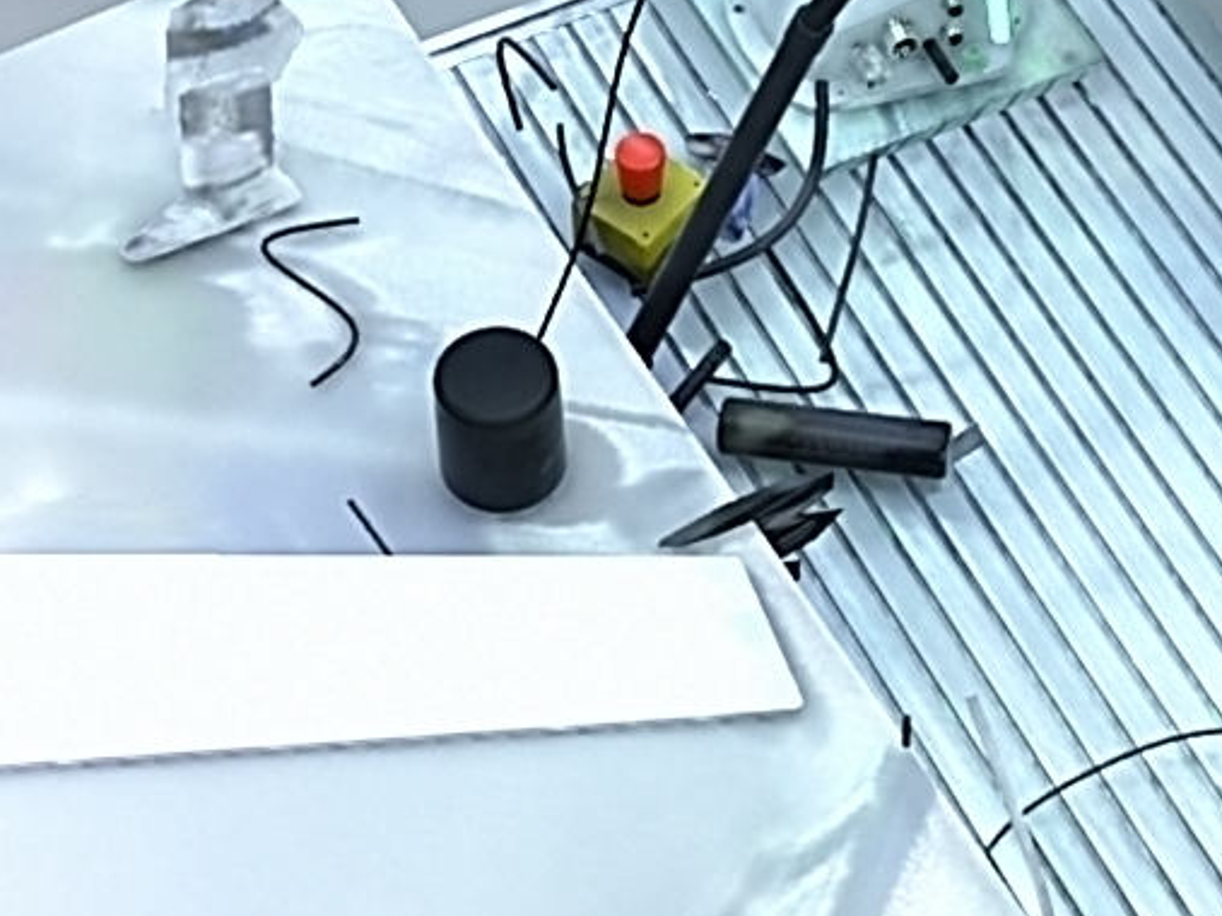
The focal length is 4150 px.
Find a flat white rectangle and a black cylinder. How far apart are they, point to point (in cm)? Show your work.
Flat white rectangle: pixel (25, 693), depth: about 250.3 cm
Black cylinder: pixel (524, 456), depth: about 255.1 cm
Offset across the image: about 32.8 cm
Depth offset = 255.1 - 250.3 = 4.8 cm
Straight-line distance = sqrt(offset across the image^2 + depth offset^2) = sqrt(32.8^2 + 4.8^2) = 33.1 cm
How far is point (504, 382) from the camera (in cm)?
253.7
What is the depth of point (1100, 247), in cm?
287.7
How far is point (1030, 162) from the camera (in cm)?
291.8
